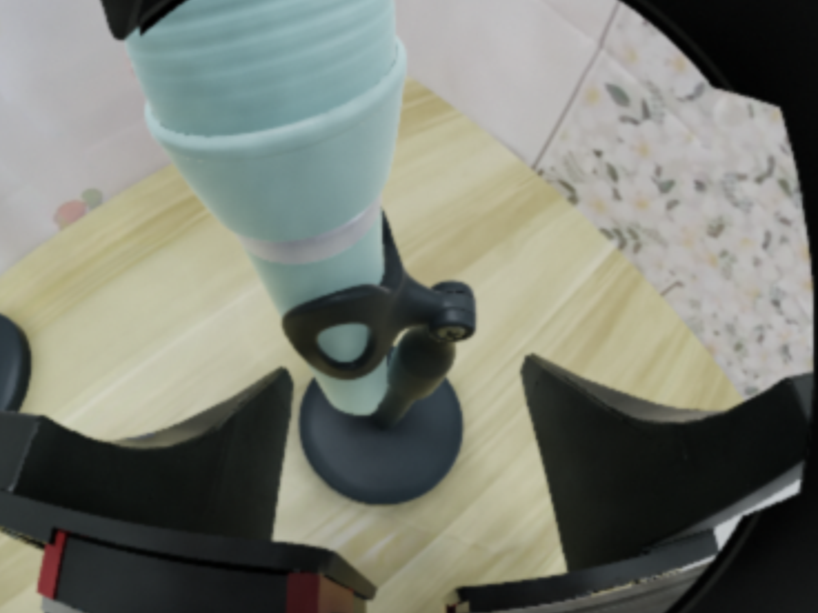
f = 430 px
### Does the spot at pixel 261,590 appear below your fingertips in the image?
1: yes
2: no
1

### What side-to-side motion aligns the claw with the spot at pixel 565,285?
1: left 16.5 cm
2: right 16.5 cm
2

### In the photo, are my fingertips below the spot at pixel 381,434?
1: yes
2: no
2

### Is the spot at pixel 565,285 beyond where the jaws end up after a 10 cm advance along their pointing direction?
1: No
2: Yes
2

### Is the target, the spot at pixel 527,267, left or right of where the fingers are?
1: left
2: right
2

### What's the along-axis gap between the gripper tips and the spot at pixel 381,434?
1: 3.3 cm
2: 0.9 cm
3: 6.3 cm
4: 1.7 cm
1

